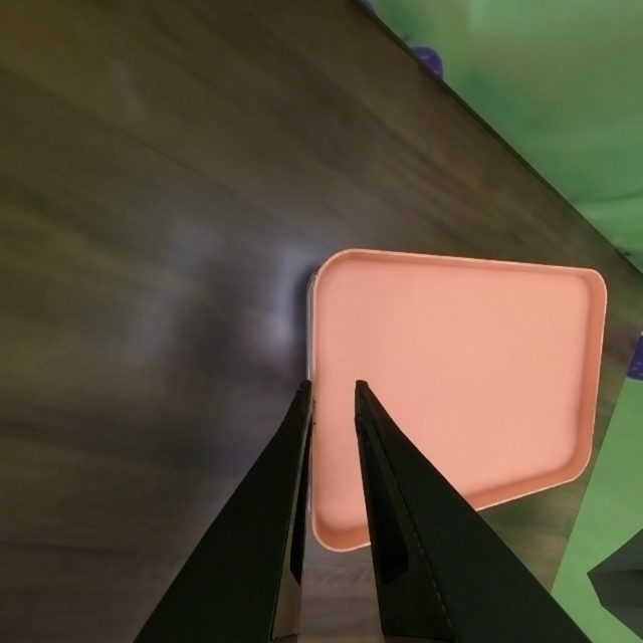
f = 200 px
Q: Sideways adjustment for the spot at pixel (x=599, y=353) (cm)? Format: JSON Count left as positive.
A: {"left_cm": -28.5}
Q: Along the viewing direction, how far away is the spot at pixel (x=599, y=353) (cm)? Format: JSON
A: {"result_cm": 21.4}
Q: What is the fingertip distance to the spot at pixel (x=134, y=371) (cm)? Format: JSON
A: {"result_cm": 15.7}
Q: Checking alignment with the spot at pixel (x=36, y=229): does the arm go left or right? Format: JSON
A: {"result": "left"}
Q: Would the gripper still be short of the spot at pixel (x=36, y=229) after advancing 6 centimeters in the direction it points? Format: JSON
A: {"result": true}
